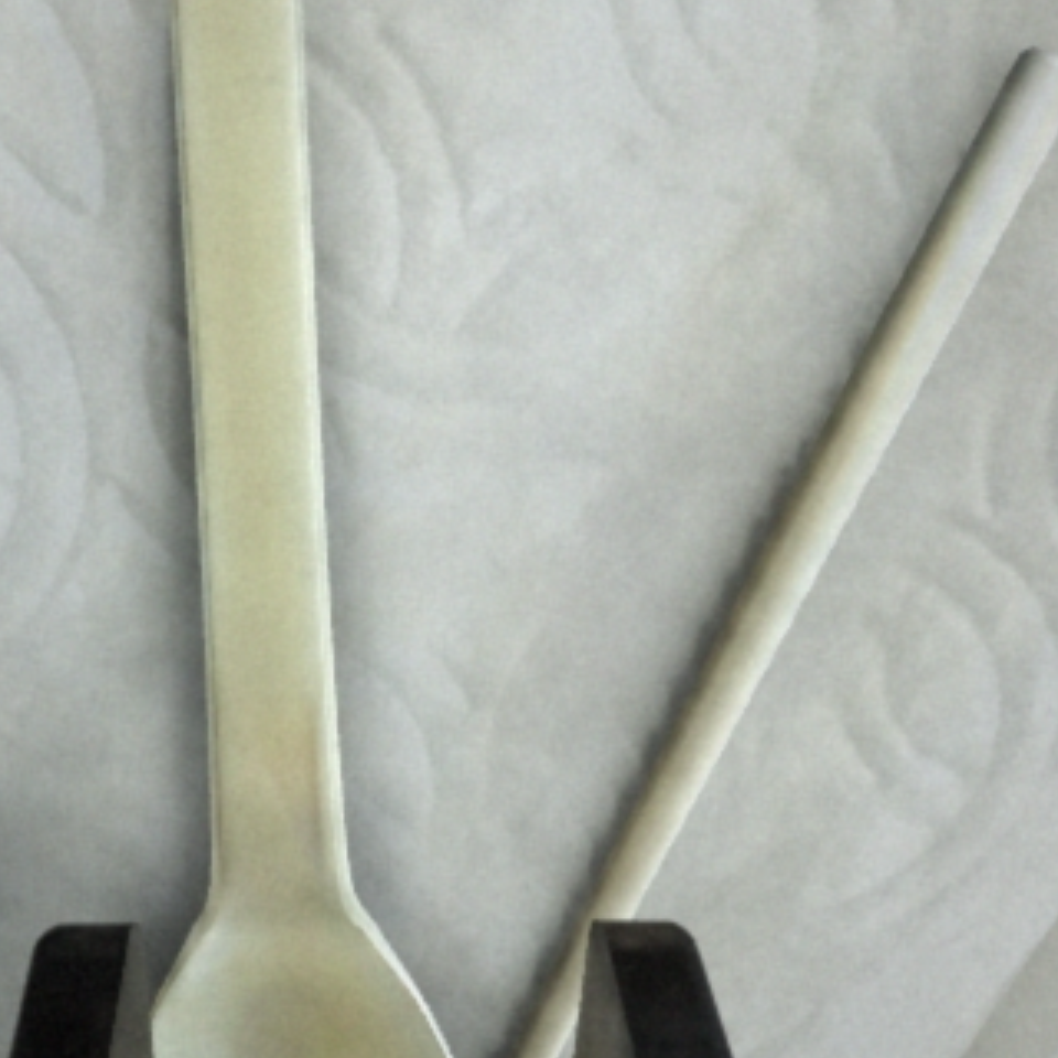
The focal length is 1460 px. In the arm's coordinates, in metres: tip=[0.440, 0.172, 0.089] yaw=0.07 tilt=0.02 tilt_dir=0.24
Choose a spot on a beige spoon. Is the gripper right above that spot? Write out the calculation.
Beige spoon: at (252, 953)
Going straight down, the gripper lands at: (343, 692)
Error right in the image ≈ -0.010 m
Error up in the image ≈ -0.028 m
Image right, in the arm's axes = (cos(yaw), sin(yaw)) = (cos(0.07), sin(0.07)) = (0.998, 0.070)
Image up, in the arm's axes = (-sin(yaw), cos(yaw)) = (-0.070, 0.998)
Move = error right * image right + error up * image up = -0.010 * (0.998, 0.070) + (-0.028) * (-0.070, 0.998) = (-0.008, -0.029) m
Goal = tip + move = (0.440, 0.172) + (-0.008, -0.029) = (0.432, 0.143) m
Distance to move = sqrt((-0.008)^2 + (-0.029)^2) = 0.030 m
Lined up (within 0.02 m)? 0.030 >= 0.02, so no
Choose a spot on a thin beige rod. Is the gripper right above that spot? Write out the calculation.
Thin beige rod: at (848, 467)
Going straight down, the gripper lands at: (343, 692)
Error right in the image ≈ 0.044 m
Error up in the image ≈ 0.027 m
Image right, in the arm's axes = (cos(yaw), sin(yaw)) = (cos(0.07), sin(0.07)) = (0.998, 0.070)
Image up, in the arm's axes = (-sin(yaw), cos(yaw)) = (-0.070, 0.998)
Move = error right * image right + error up * image up = 0.044 * (0.998, 0.070) + 0.027 * (-0.070, 0.998) = (0.042, 0.030) m
Goal = tip + move = (0.440, 0.172) + (0.042, 0.030) = (0.482, 0.202) m
Distance to move = sqrt(0.042^2 + 0.030^2) = 0.052 m
Lined up (within 0.02 m)? 0.052 >= 0.02, so no
